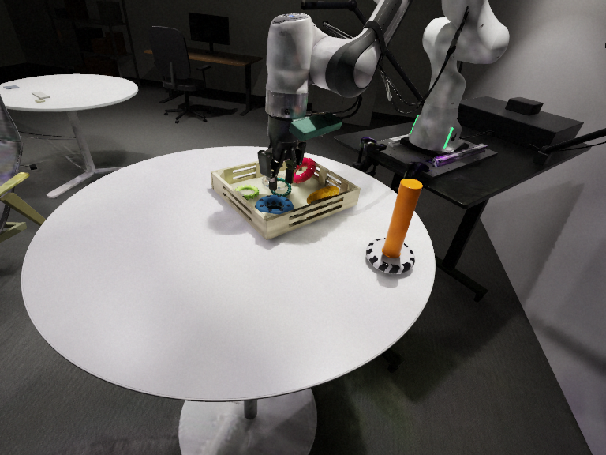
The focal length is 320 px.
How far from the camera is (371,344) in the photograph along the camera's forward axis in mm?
524

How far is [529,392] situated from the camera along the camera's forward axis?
1.606 metres

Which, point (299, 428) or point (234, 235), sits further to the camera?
point (299, 428)

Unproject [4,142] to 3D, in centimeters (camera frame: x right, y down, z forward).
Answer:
(-170.4, -48.4, 181.4)

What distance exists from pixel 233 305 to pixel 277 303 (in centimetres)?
7.8

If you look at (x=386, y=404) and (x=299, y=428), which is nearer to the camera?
(x=299, y=428)

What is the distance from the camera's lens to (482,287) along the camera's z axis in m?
2.063

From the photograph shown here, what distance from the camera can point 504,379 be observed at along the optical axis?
5.427ft

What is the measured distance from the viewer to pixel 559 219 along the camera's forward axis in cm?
189.4

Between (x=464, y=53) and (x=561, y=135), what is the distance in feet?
2.513

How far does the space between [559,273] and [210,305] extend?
204.5 cm

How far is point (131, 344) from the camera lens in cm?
48.8

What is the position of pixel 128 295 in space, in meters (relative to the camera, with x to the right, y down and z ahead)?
(-0.310, 0.121, 0.564)

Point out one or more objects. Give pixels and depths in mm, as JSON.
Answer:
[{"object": "dimpled ring", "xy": [331, 189], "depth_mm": 776}, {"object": "toy", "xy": [398, 261], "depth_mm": 661}]

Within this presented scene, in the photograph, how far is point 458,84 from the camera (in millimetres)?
1014

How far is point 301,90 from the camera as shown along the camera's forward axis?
0.633 meters

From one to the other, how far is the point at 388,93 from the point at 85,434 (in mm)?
1678

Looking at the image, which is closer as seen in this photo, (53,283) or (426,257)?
(53,283)
